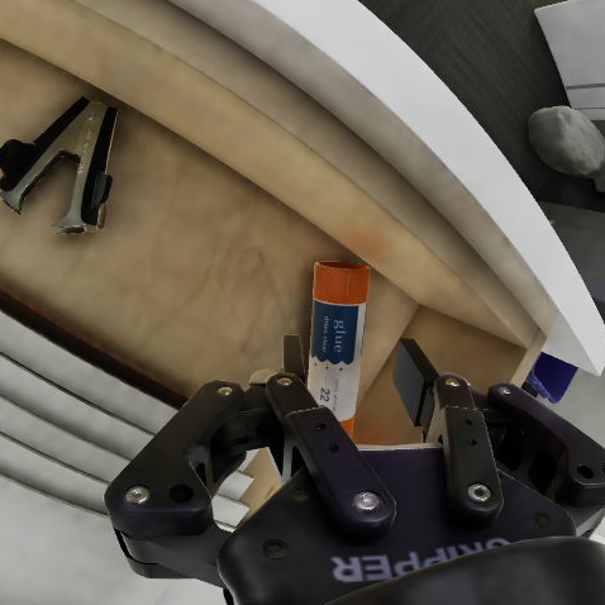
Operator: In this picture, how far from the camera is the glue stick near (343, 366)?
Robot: 18.9 centimeters
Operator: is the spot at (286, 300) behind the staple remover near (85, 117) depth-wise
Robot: yes
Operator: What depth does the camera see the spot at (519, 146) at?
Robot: 118.2 centimeters
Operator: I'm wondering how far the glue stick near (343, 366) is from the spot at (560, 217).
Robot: 125.9 centimeters
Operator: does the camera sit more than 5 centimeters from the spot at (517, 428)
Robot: yes
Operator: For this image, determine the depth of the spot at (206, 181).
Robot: 17.0 centimeters
